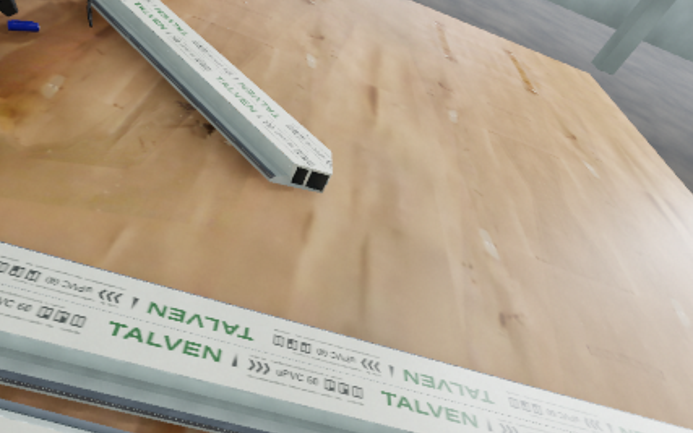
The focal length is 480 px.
Q1. the depth at pixel (43, 287)? Reply in plain English.
A1. It's roughly 0.372 m from the lens.

Q2. What is the Euclidean distance between pixel (43, 287) and the short white profile near (279, 140)? Reply in plain English.
A2. ~0.369 m

Q3. Is the distance from the camera to the short white profile near (279, 140) greater than the distance to pixel (43, 312)? Reply YES or NO.
A3. YES

Q4. Would you say pixel (343, 365) or pixel (112, 396) is farther from the camera? Reply in plain English.
A4. Pixel (343, 365) lies farther out.

Q5. What's the distance to pixel (51, 385) from the camera position? Reply in plain English.
A5. The camera is 0.349 m from pixel (51, 385).

